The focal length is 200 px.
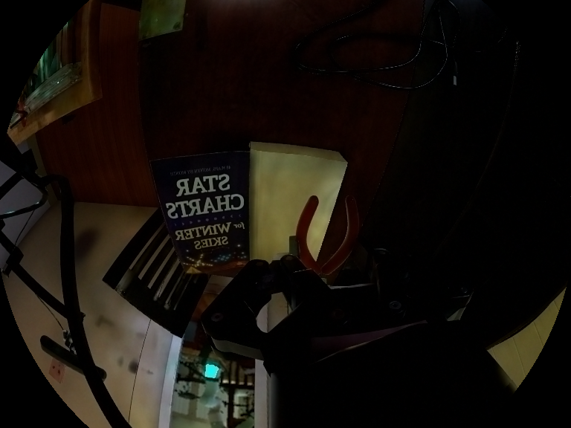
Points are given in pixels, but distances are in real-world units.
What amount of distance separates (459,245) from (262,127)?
0.492m

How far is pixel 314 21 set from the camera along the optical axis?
5.28 inches

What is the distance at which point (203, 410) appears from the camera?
405 mm

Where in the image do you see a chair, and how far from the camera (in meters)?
(178, 321), 0.516 meters

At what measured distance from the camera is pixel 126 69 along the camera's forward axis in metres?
0.650

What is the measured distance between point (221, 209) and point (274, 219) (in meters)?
0.069

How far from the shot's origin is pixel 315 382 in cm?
3.4

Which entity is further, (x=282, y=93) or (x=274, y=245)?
(x=274, y=245)

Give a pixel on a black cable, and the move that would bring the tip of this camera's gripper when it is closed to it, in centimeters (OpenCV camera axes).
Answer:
(452,61), offset (16.8, -21.1, -4.1)

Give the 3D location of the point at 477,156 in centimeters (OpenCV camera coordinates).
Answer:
(32.2, -9.7, 21.5)

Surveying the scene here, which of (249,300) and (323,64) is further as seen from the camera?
(323,64)

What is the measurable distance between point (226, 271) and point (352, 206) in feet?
1.065

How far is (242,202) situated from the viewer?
233mm

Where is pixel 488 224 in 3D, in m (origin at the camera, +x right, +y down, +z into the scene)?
(0.382, 0.019, 0.238)

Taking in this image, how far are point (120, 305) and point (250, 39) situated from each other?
3.574 feet

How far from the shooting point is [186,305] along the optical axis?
1.844ft

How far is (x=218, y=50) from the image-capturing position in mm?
154

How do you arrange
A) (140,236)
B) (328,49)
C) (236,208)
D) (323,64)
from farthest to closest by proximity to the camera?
(140,236) → (236,208) → (323,64) → (328,49)

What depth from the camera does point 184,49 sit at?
0.485ft
